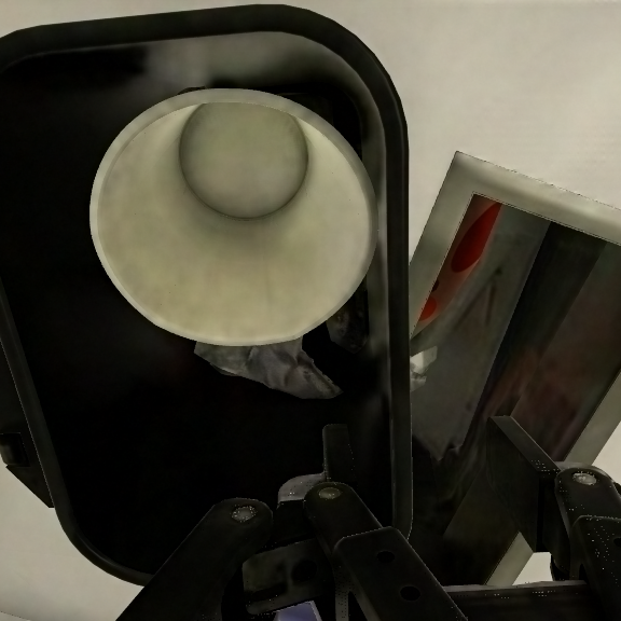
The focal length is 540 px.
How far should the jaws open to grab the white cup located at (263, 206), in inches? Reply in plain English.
Around 3.6 inches, I'd say.

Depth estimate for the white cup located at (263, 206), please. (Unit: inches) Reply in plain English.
Maybe 10.6 inches.

